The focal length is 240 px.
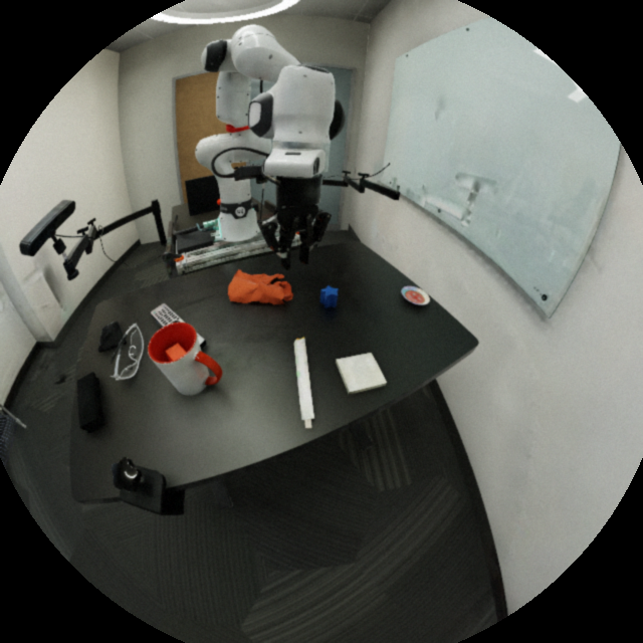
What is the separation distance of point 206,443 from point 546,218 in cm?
109.3

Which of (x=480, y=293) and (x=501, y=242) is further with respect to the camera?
(x=480, y=293)

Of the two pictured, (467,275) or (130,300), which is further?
(467,275)

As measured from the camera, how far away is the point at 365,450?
1.09m

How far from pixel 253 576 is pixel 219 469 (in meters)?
0.91

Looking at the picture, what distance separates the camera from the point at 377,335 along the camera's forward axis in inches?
21.27

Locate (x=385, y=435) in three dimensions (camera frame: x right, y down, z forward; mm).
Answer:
(341, 610, 1157)

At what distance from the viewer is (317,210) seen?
0.39 m

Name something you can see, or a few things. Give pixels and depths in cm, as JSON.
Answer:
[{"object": "orange cloth", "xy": [239, 287], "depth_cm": 57.9}, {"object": "flat black pouch", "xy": [113, 334], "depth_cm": 44.2}, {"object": "black table clamp", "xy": [144, 493], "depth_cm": 21.0}]

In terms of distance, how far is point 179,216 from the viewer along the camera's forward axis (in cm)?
123.7

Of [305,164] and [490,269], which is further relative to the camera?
[490,269]

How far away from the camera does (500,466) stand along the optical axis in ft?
2.34

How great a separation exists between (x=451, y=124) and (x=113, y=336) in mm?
1646

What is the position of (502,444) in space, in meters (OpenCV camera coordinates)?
(0.783, 0.531, 0.734)

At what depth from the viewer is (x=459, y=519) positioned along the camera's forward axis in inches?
30.33

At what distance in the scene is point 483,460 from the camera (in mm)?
829

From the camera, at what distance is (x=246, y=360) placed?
0.46 m

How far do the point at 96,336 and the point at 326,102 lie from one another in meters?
0.73
